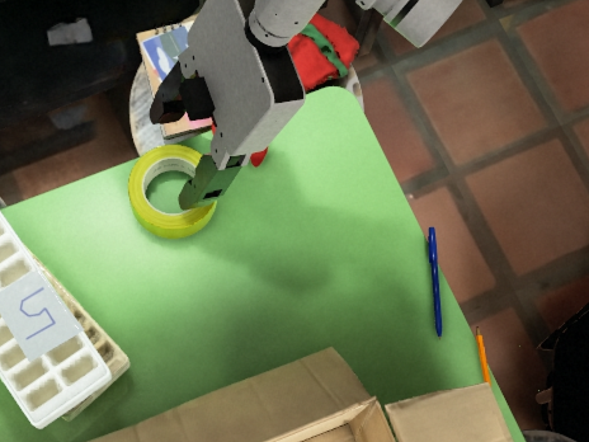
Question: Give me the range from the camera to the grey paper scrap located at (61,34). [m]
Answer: Around 1.87 m.

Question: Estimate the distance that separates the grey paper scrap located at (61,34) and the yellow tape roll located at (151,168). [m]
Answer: Around 0.73 m.

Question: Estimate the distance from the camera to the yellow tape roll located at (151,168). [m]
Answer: Around 1.25 m.

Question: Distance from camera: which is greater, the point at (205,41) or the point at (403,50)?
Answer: The point at (403,50).

